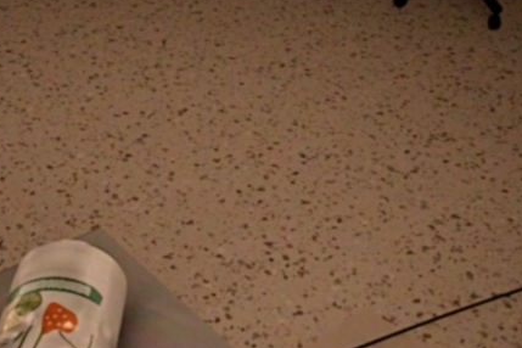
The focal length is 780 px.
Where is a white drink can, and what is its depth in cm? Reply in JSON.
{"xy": [44, 297], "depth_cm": 42.0}
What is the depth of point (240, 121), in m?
2.32
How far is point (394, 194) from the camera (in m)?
2.07
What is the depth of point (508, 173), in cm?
218.3
